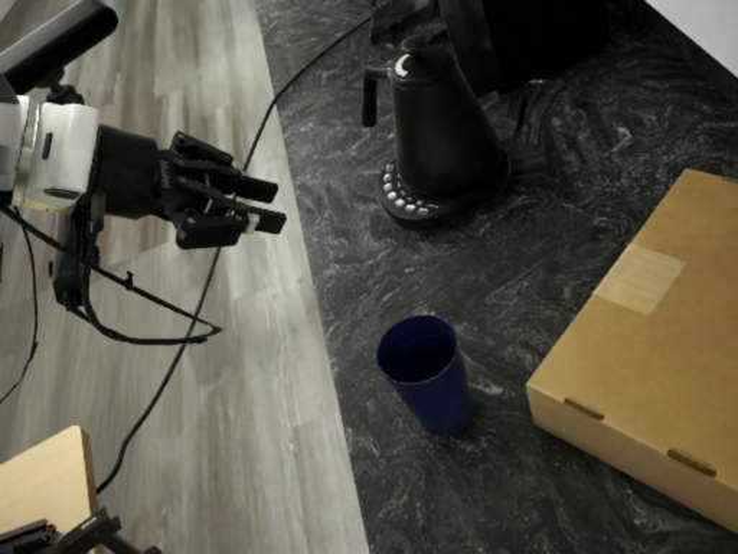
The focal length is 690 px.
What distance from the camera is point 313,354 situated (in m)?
2.009

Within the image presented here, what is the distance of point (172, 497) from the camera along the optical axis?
184.0 cm

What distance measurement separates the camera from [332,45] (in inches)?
52.88

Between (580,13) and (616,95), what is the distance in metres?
0.138

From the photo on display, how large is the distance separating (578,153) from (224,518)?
1.292m

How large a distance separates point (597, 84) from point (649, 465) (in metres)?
0.626

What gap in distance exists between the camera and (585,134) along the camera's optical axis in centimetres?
96.3

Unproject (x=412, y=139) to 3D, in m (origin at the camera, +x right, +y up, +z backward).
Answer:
(0.056, 0.174, -0.877)

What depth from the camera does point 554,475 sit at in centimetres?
66.5

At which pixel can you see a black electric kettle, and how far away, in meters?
(460, 155), 0.879 meters

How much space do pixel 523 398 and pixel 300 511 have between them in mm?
1113

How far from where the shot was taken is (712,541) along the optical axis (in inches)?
23.05

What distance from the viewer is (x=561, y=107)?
1018mm

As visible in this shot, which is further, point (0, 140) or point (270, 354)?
point (270, 354)

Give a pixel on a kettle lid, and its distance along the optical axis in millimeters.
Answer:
(418, 65), 841 millimeters

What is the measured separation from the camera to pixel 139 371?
2188 millimetres

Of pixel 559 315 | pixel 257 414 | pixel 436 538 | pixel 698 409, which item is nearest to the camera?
pixel 698 409

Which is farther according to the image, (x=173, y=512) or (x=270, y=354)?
(x=270, y=354)

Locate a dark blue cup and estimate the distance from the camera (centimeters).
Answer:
(437, 393), 65.7 centimeters

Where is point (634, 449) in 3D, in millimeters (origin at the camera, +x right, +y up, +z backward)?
(227, -147, -593)
